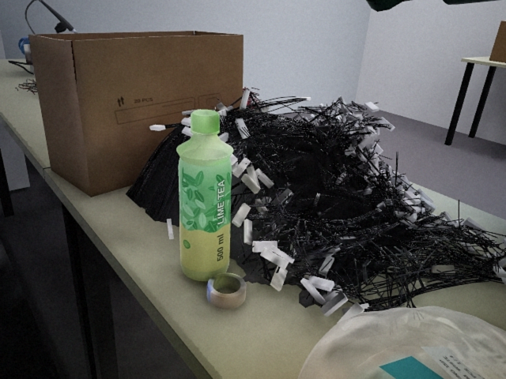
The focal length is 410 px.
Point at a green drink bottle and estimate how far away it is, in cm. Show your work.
Position in the image: (202, 247)
Endpoints: (179, 204), (230, 206)
Size in pixels = sqrt((230 - 179)^2 + (206 - 204)^2) = 51 px
Real size: about 6.1 cm
Depth = focal length * real size / size in pixels = 410 * 6.1 / 51 = 49.0 cm
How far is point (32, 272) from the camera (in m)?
1.660
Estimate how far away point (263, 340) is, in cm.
43.4
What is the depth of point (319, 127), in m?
0.710
